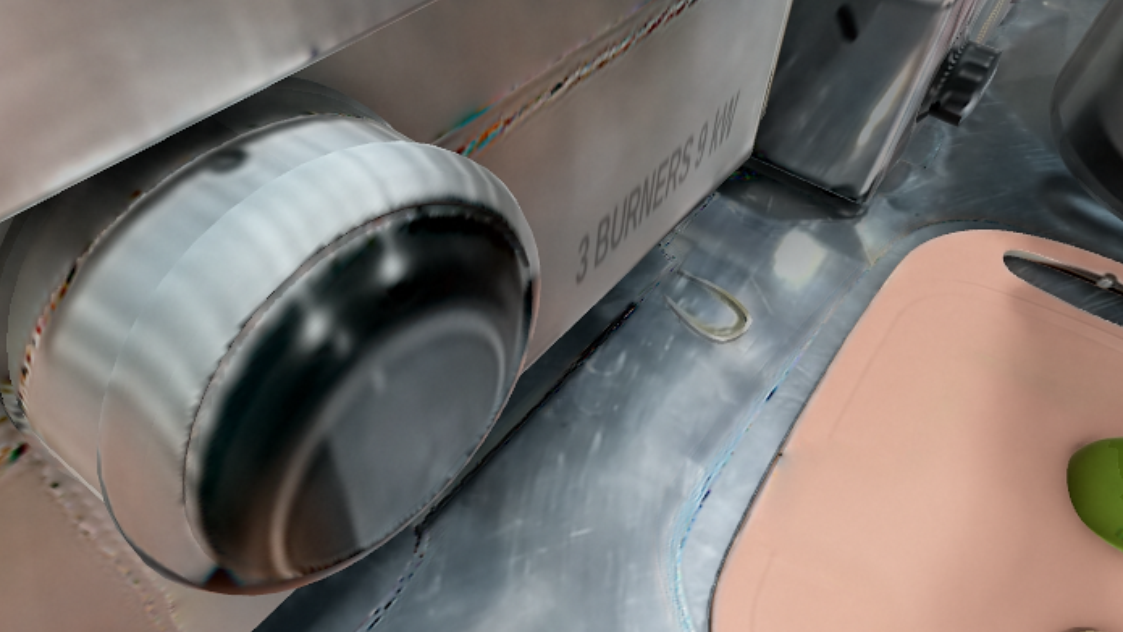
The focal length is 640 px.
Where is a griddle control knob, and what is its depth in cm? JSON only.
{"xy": [246, 270], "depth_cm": 6.6}
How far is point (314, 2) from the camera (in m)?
0.074
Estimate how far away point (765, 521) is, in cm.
27.4
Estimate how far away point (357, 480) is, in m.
0.101
